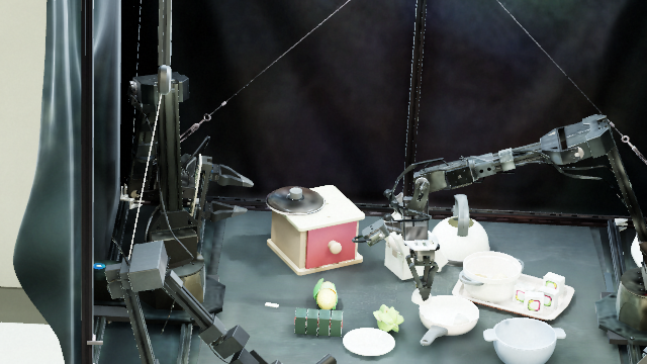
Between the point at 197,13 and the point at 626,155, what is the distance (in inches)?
37.38

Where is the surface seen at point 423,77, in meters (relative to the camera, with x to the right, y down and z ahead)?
(0.207, -0.217, 4.830)

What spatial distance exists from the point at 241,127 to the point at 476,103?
0.496 metres

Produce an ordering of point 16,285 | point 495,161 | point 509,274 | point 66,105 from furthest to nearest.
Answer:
1. point 16,285
2. point 509,274
3. point 495,161
4. point 66,105

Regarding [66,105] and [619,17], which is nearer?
[66,105]

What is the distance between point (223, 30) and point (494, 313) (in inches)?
31.91

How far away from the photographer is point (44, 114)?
3.860 meters

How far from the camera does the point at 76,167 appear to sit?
4107 millimetres

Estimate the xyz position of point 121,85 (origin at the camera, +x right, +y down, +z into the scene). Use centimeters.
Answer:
(-42.0, -20.1, 485.0)

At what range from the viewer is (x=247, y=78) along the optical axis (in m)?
4.838

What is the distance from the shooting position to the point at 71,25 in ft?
13.124

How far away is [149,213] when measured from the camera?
4919 millimetres

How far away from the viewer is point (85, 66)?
157.31 inches

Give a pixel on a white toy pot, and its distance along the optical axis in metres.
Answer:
(480,291), 4.626 metres

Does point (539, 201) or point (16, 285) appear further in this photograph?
point (16, 285)

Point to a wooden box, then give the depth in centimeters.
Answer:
(298,237), 468.6 centimeters

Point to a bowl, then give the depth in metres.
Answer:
(531, 338), 4.493 metres

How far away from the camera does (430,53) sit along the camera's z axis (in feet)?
15.763

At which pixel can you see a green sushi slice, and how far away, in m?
(310,329), 4.492 m

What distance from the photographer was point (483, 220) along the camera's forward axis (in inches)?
195.02

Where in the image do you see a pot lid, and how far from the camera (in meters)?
(283,199), 4.731 meters

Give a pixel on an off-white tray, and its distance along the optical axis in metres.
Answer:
[551, 314], 4.588 metres

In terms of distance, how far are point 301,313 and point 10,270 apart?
1611 mm
